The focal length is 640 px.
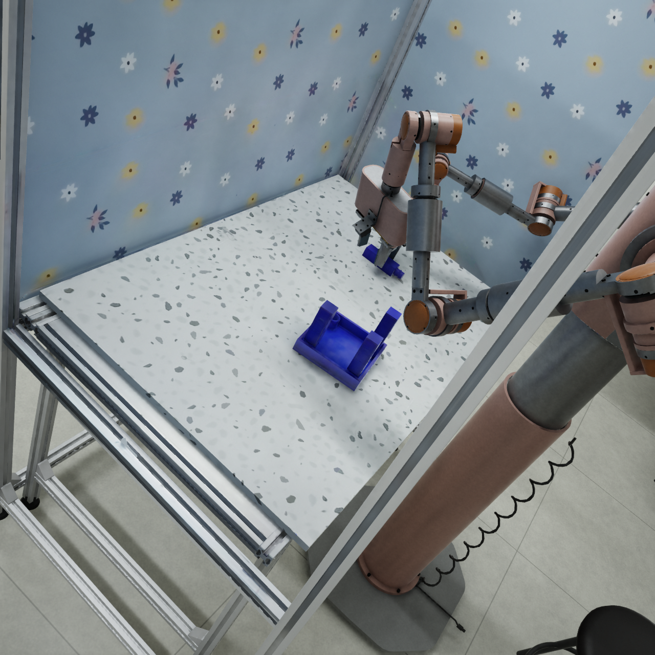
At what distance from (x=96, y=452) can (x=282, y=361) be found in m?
0.831

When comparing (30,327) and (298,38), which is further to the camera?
(298,38)

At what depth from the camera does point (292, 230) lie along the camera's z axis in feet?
5.671

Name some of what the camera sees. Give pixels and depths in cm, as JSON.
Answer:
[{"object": "blue leg", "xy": [373, 337], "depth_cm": 131.7}]

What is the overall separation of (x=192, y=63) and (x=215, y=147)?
241 mm

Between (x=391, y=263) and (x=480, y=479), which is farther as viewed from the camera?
(x=391, y=263)

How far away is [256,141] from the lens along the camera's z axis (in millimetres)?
1582

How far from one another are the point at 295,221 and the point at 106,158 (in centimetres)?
65.5

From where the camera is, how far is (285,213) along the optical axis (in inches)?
69.97

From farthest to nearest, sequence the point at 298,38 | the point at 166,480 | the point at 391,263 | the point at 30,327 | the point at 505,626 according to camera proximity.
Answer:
the point at 505,626
the point at 391,263
the point at 298,38
the point at 30,327
the point at 166,480

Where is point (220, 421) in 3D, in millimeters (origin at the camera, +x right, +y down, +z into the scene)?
(-197, 173, 1183)

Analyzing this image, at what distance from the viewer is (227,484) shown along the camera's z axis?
3.660ft

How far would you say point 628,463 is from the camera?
2.844 m

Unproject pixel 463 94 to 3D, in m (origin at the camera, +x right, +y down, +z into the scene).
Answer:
(0.380, -0.651, 1.802)

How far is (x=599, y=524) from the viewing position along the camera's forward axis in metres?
2.494

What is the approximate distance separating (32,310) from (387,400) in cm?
73.6

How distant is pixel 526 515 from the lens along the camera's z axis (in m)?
2.379

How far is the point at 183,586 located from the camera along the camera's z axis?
67.00 inches
